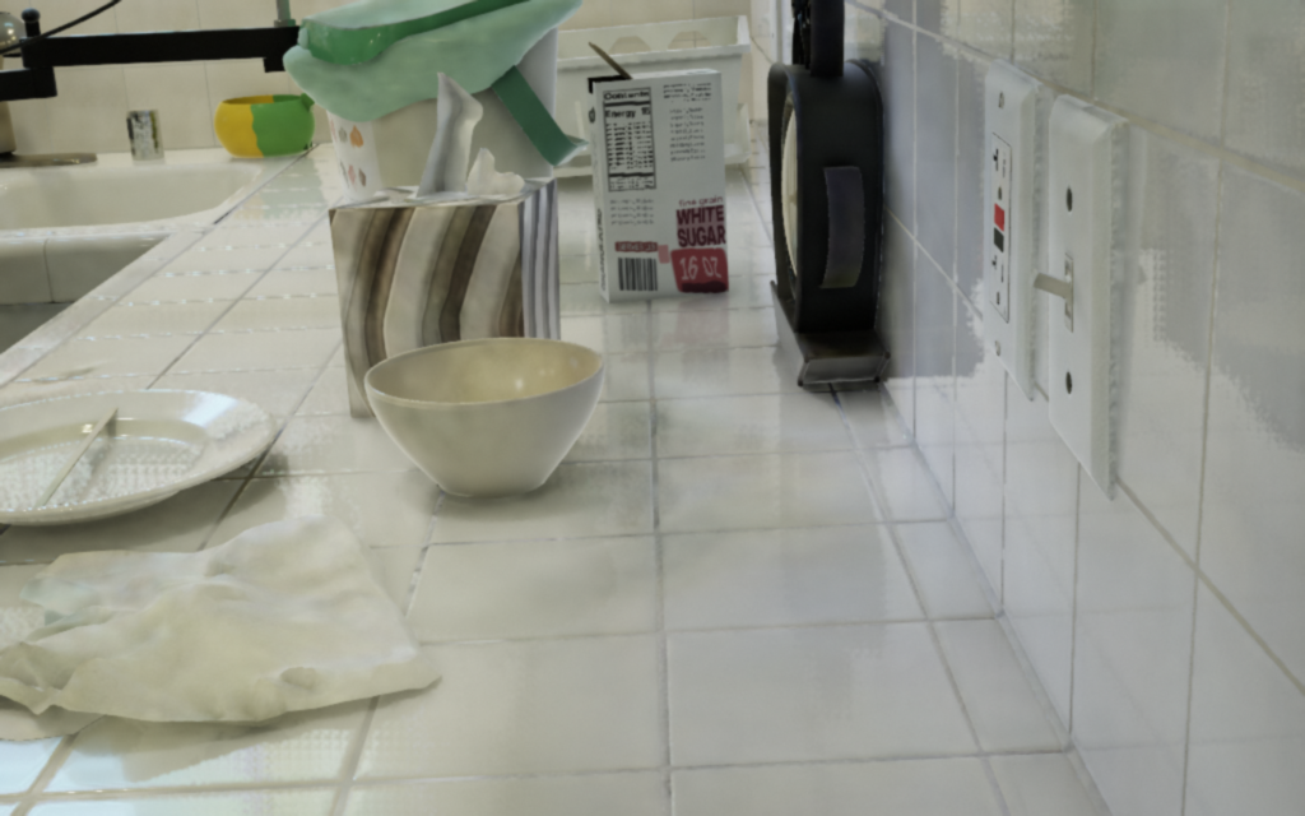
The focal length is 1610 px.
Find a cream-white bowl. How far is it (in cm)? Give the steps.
Location: (431, 399)
Edge pixels: (377, 418), (590, 418)
Apparent span = 590 - 377 = 213 px
Physical span ≈ 10.8 cm
Distance = focal length * physical span / apparent span = 1610 * 10.8 / 213 = 81.6 cm
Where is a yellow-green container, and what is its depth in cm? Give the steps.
Location: (242, 131)
Edge pixels: (214, 128), (315, 124)
Apparent span = sqrt((315 - 214)^2 + (128 - 124)^2) = 101 px
Physical span ≈ 13.0 cm
Distance = focal length * physical span / apparent span = 1610 * 13.0 / 101 = 207.2 cm
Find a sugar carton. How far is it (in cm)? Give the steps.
Location: (673, 247)
Edge pixels: (652, 72), (667, 298)
Apparent span = sqrt((667 - 652)^2 + (298 - 72)^2) = 226 px
Physical span ≈ 17.2 cm
Distance = focal length * physical span / apparent span = 1610 * 17.2 / 226 = 122.5 cm
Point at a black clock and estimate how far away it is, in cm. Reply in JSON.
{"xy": [836, 221], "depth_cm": 90.7}
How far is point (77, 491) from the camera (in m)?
0.85
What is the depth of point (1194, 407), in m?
0.42
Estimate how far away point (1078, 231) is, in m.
0.50
